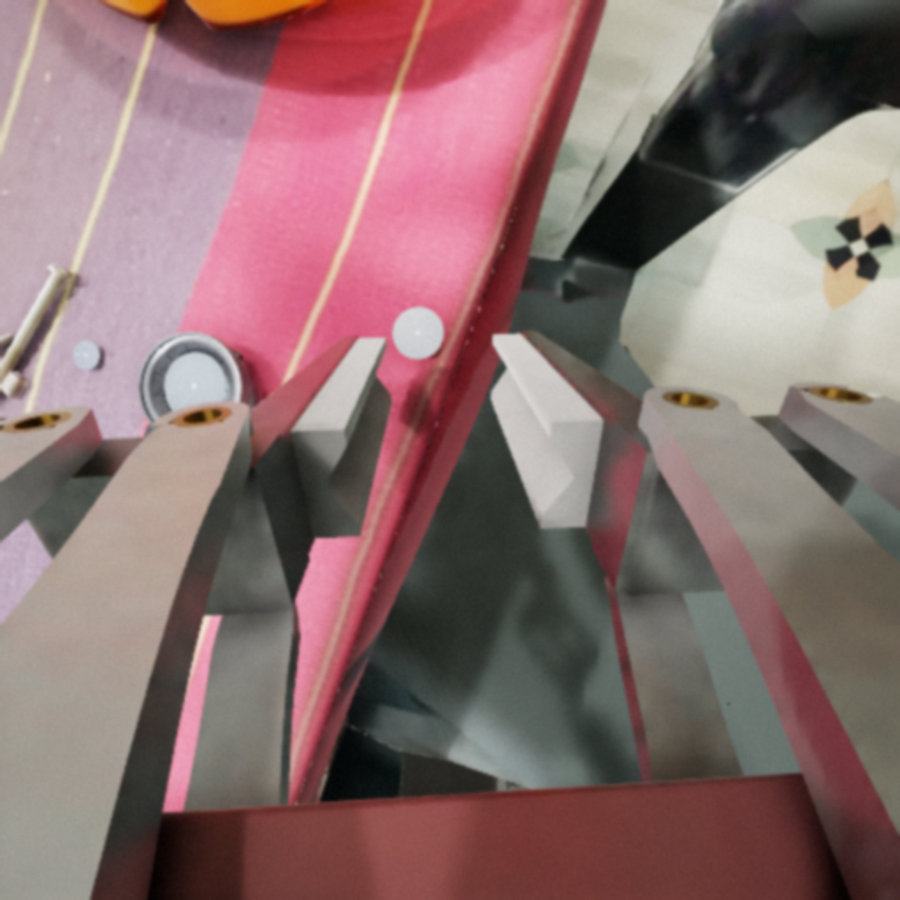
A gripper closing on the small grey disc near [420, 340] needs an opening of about 0.016 m.
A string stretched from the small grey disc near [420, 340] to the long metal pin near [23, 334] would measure 0.141 m.
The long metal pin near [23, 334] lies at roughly 0.141 m from the camera.
